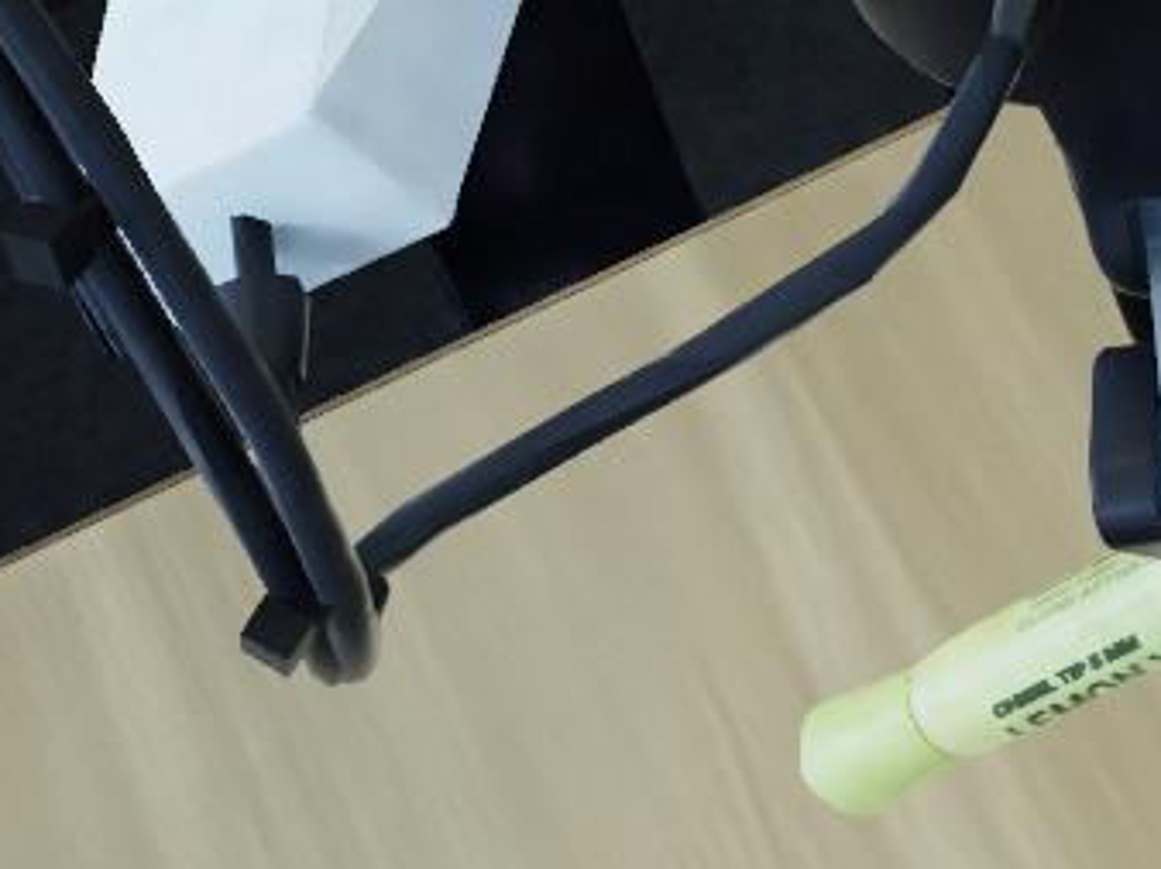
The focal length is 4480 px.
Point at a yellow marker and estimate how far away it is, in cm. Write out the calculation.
Position in the image: (1128, 599)
Edge pixels: (1068, 573), (1123, 683)
Span in the image = √((1123 - 1068)² + (683 - 573)²) = 123 px
Actual span ≈ 1.7 cm
Distance = focal length · actual span / span in the image = 4480 · 1.7 / 123 = 61.9 cm
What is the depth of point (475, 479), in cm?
43.7
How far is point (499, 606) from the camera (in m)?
0.891
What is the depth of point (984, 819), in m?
0.839
